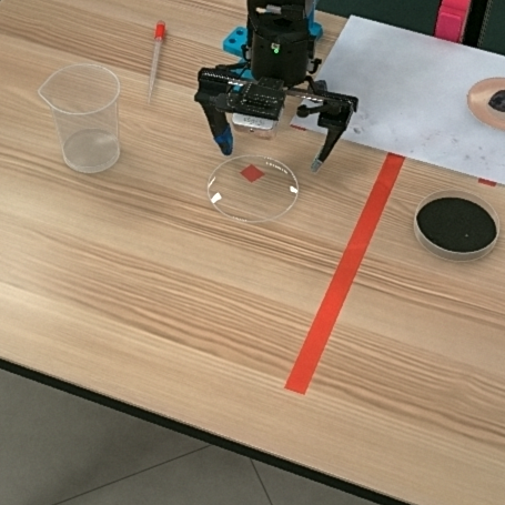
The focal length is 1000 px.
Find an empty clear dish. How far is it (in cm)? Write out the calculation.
Pixel: (240, 182)
Opposite edges: (207, 189), (298, 189)
Size in the image = 298 - 207 = 91 px
Physical size ≈ 9.6 cm
Depth = focal length × physical size / size in the image = 1000 × 9.6 / 91 = 105.5 cm
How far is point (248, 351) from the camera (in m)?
0.934
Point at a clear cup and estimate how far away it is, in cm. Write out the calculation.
Pixel: (91, 140)
Opposite edges: (70, 65), (109, 166)
Size in the image = √((109 - 70)² + (166 - 65)²) = 108 px
Physical size ≈ 11.3 cm
Depth = focal length × physical size / size in the image = 1000 × 11.3 / 108 = 104.6 cm
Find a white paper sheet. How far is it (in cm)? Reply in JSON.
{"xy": [423, 130], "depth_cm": 113.5}
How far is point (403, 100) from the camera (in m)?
1.166
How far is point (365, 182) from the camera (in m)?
1.081
